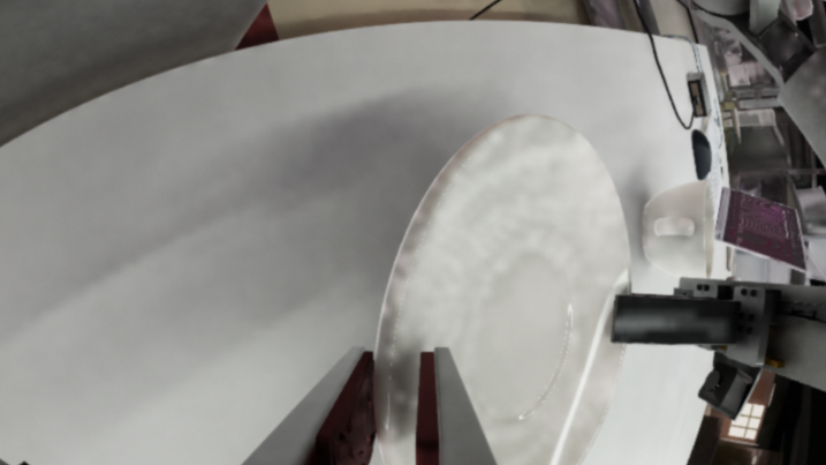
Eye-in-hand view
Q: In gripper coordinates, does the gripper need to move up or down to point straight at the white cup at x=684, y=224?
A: Up.
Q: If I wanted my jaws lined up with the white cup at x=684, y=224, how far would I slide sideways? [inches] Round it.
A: 8 inches right.
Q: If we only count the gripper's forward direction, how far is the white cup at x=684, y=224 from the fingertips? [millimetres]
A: 179 millimetres.
